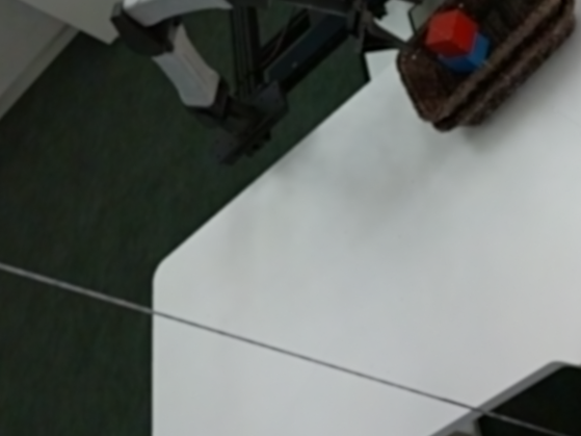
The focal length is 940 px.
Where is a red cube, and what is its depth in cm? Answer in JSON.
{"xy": [442, 46], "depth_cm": 139.8}
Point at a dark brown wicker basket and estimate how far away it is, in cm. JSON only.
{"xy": [515, 76], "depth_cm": 141.1}
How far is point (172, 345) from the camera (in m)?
1.841
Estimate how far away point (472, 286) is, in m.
1.346
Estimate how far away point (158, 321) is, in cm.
191.6
